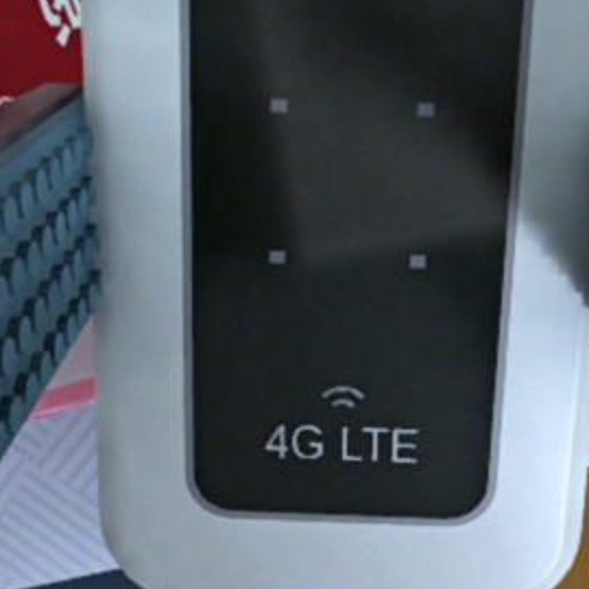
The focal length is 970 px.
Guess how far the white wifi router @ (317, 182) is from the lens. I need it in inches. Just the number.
4.0

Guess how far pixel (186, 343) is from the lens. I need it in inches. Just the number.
4.2

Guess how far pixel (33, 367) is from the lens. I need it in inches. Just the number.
3.4

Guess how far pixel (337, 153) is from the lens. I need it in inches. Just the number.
3.9

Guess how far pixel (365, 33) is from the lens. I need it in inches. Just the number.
3.8

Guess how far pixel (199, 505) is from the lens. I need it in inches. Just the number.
4.4

